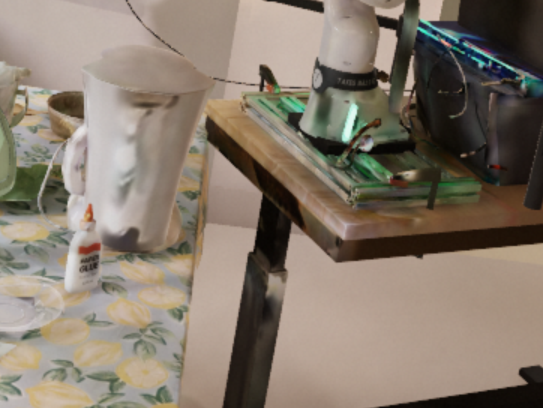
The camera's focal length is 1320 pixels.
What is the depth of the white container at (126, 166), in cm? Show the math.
Physical span ≈ 35.3 cm
Edge pixels: (107, 250), (155, 46)
Span in pixels = sqrt((155 - 107)^2 + (250 - 46)^2) = 210 px
Distance = focal length * physical span / span in pixels = 1320 * 35.3 / 210 = 221.9 cm
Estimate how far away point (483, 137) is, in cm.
260.5
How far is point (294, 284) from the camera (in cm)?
386.1
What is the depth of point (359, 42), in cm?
251.0
